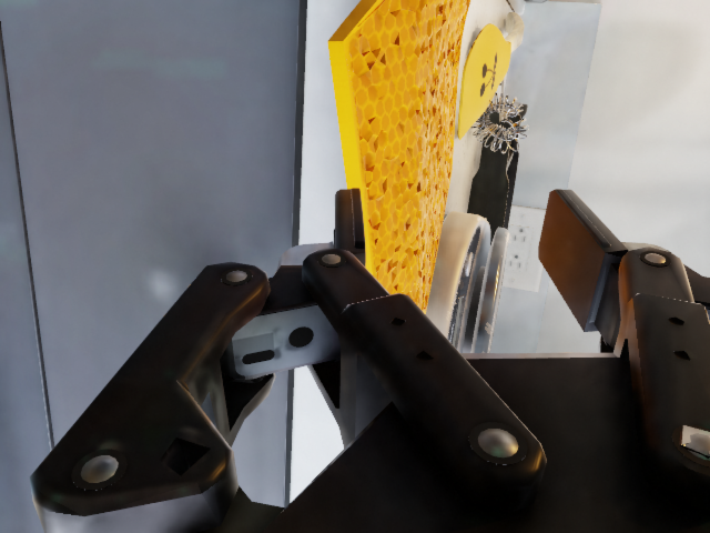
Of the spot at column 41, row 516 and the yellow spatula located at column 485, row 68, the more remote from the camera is the yellow spatula located at column 485, row 68.
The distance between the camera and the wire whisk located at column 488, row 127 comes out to forty-four centimetres.
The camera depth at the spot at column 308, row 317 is twelve centimetres.
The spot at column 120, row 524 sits seven centimetres from the camera.
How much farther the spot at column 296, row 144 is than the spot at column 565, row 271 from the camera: eleven centimetres.
